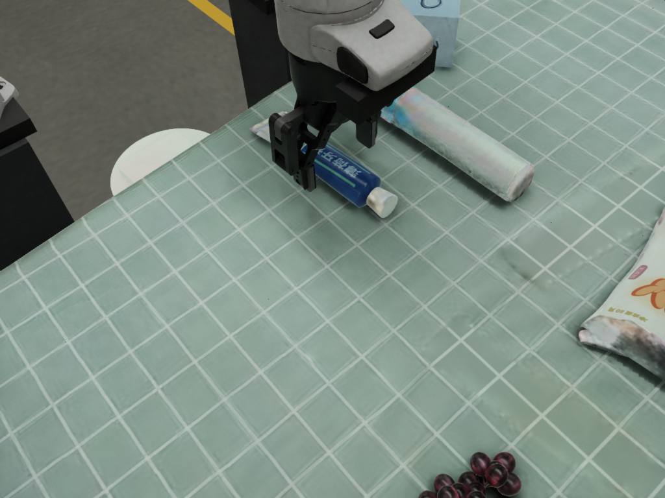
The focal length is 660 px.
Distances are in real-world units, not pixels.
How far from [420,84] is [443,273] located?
0.269 m

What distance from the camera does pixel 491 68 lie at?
79.6cm

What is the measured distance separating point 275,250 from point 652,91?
481 millimetres

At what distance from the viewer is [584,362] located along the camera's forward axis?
0.570m

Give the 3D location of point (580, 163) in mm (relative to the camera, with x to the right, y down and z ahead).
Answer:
(266, -92, 703)

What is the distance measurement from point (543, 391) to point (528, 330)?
0.191 ft

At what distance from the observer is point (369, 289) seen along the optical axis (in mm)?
620

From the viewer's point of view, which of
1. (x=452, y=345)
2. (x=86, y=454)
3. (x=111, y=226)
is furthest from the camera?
(x=111, y=226)

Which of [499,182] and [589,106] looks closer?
[499,182]

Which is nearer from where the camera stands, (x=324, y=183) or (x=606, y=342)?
(x=606, y=342)

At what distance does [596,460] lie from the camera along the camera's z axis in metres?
0.521

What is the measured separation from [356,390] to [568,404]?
6.97 inches

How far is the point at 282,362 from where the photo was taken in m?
0.579

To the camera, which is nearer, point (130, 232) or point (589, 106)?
point (130, 232)

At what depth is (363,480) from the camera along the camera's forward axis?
0.518m

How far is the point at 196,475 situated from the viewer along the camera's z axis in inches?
20.65

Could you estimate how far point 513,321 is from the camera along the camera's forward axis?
1.953 feet

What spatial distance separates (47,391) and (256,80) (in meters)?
0.642

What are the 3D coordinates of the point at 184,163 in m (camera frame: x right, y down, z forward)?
(-0.163, -0.095, 0.722)

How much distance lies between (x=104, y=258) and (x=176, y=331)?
11.7 centimetres

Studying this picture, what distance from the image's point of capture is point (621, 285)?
589mm

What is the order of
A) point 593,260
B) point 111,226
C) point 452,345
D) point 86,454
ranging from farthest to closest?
1. point 111,226
2. point 593,260
3. point 452,345
4. point 86,454

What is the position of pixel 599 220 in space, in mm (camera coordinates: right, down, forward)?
(268, -28, 658)
